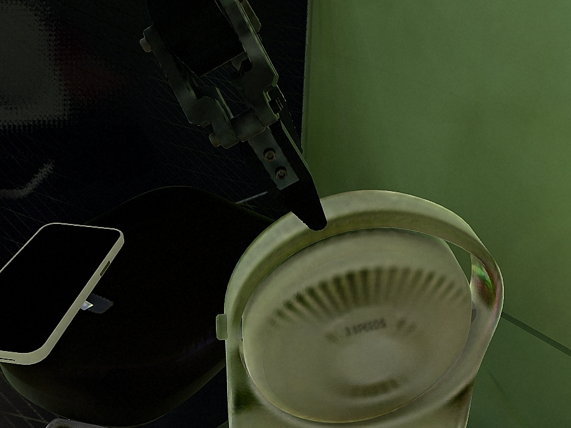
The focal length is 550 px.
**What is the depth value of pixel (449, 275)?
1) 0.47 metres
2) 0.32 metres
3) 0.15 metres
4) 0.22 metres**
2)

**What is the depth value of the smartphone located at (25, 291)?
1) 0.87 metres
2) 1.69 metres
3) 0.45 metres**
3)

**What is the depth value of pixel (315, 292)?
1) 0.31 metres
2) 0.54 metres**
1)

